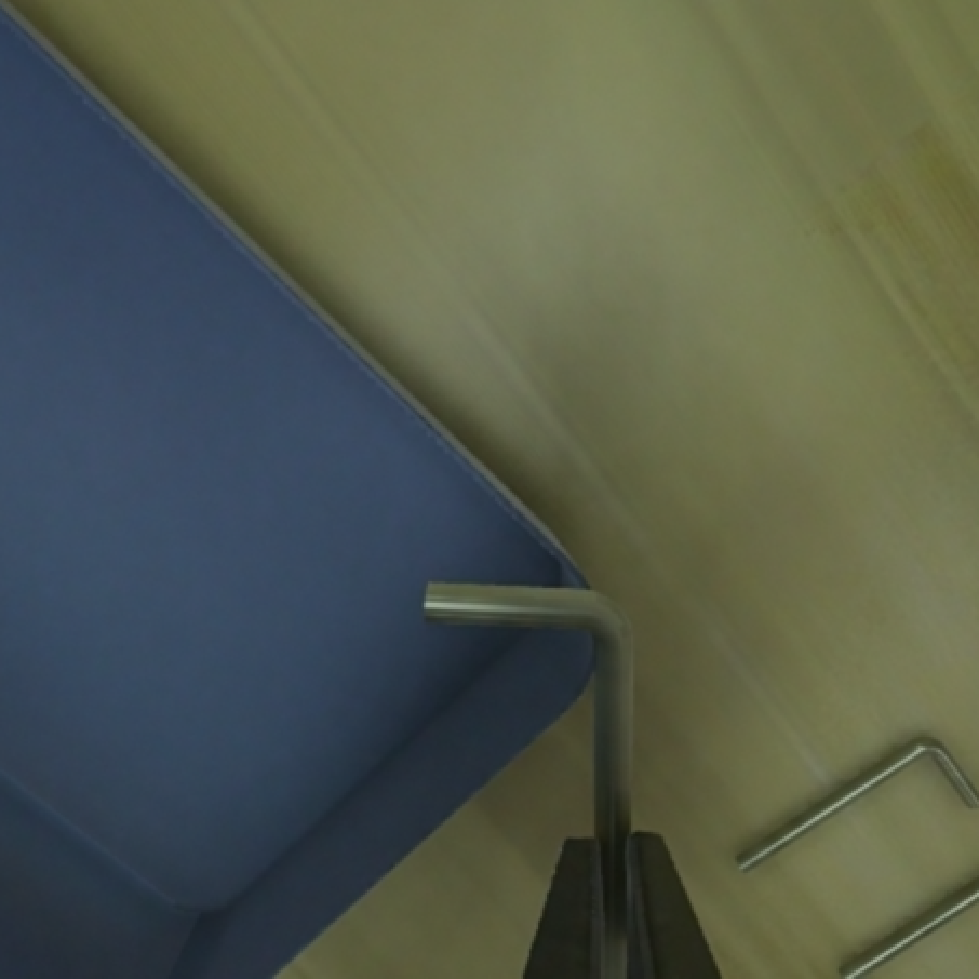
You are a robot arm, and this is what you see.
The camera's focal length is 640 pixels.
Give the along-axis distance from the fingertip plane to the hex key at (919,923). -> Around 7.2 cm to go.
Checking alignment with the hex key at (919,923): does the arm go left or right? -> I'd say right.
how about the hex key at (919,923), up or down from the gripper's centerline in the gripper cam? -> Nudge it down.
